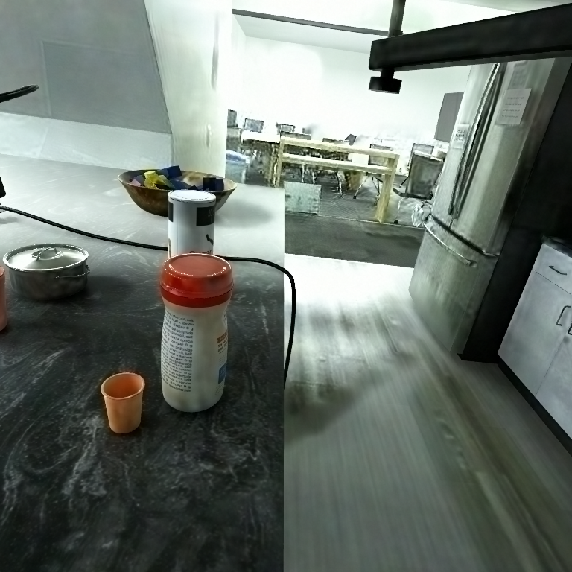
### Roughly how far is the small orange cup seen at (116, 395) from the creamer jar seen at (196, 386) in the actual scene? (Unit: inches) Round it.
approx 3 inches

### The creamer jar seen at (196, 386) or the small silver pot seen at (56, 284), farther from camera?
Looks like the small silver pot.

